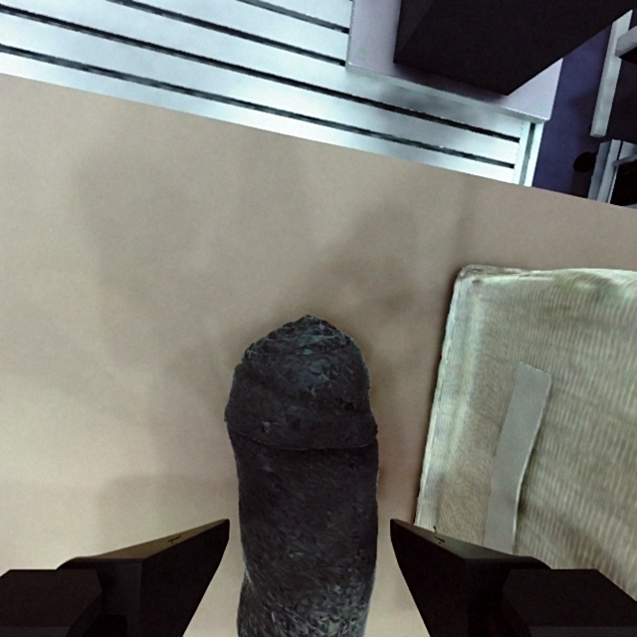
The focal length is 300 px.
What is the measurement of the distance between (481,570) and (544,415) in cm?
8.1

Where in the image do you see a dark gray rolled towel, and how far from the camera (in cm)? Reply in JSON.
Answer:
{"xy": [330, 465], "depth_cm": 13.6}

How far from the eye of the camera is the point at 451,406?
218 millimetres

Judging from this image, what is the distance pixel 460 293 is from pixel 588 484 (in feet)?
0.400

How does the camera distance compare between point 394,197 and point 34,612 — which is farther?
point 394,197

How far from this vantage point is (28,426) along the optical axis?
0.558 feet

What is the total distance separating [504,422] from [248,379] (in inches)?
5.43

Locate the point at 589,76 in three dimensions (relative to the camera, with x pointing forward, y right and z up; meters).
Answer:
(1.184, 1.089, 0.973)

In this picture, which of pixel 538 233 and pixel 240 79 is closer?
pixel 538 233

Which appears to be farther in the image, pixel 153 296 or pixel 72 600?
pixel 153 296

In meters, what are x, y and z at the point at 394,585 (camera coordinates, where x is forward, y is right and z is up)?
(0.244, 0.063, -0.221)

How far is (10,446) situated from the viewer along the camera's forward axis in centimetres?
17.0

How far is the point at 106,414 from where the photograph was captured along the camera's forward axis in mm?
178

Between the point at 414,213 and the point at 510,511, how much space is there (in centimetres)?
17.7

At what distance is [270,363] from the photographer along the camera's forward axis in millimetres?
134

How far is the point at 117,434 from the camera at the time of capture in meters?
0.181

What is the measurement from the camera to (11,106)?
14.6 cm

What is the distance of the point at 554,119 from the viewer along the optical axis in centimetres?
118.5
